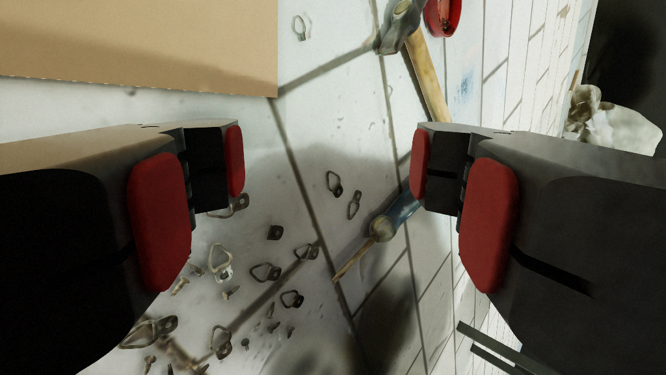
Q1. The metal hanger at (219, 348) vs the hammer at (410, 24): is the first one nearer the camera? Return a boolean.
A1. true

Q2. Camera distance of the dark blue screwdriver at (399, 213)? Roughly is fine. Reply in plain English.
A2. Somewhere near 0.32m.

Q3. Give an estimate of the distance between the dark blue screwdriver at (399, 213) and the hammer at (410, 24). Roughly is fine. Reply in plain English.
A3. My estimate is 0.18m.

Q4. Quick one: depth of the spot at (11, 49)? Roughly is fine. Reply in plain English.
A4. 0.11m or so.

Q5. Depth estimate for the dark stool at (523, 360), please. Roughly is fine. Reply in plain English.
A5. It's roughly 0.61m from the lens.

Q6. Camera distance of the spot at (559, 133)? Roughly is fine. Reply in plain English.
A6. Looks like 1.28m.

